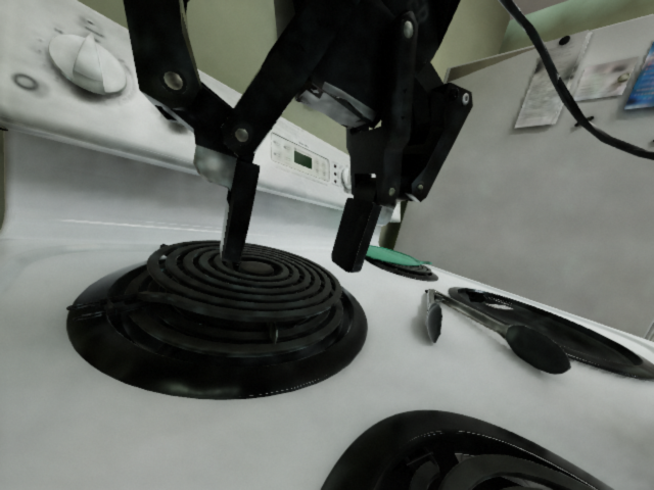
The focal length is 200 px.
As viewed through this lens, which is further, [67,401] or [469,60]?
[469,60]

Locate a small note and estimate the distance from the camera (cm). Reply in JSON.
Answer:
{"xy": [594, 79], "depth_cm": 55.8}

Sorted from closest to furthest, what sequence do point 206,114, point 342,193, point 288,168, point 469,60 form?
point 206,114, point 288,168, point 342,193, point 469,60

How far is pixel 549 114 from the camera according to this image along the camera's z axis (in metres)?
0.61

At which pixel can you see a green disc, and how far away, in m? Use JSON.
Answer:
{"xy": [427, 262], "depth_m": 0.546}

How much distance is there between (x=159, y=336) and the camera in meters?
0.12

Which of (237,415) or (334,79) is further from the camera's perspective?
(237,415)

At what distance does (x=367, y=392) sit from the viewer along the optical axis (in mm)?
128

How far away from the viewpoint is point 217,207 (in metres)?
0.34

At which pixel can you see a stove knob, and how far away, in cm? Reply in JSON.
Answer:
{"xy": [109, 76], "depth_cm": 20.5}

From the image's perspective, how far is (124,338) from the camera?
116 mm

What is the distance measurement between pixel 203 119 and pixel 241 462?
124 millimetres

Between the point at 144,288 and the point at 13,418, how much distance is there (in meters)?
0.13

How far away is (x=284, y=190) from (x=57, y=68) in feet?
0.82

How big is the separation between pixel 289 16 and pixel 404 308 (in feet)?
0.96

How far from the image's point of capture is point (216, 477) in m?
0.07

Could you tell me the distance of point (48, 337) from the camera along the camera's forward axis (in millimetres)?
111

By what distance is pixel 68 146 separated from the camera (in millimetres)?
226

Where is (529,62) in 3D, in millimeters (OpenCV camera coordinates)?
(642, -577, 647)

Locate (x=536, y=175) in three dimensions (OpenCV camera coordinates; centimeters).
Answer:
(64.7, -21.6, 63.0)
